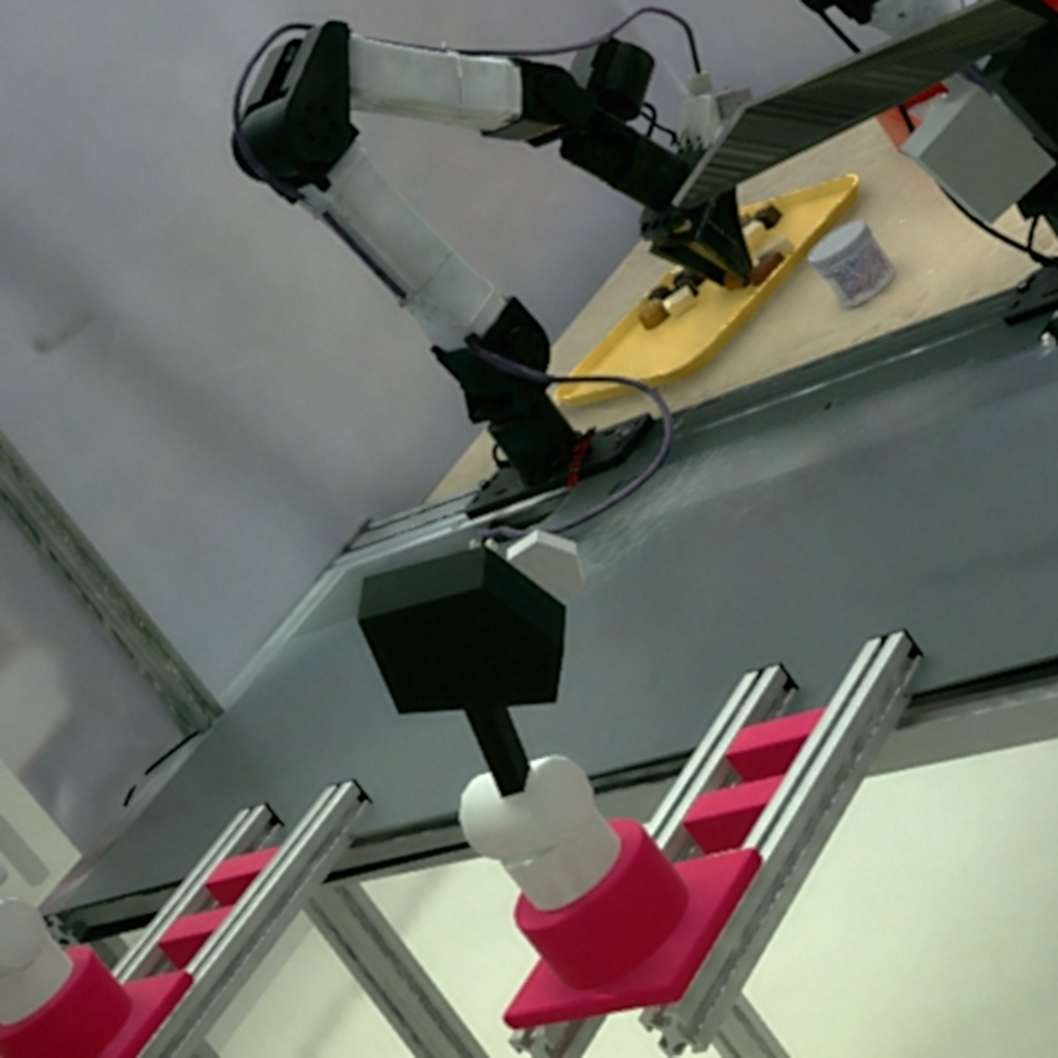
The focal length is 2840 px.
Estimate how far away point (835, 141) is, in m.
2.863
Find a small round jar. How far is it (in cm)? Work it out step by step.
Pixel: (872, 262)
Edges: (832, 293), (887, 255)
Size in the image = √((887 - 832)² + (293 - 255)²) = 67 px
Real size ≈ 5.6 cm
Distance from the camera = focal length × real size / size in the image = 2840 × 5.6 / 67 = 237.4 cm
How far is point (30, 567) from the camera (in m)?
2.399
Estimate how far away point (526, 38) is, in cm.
304.4
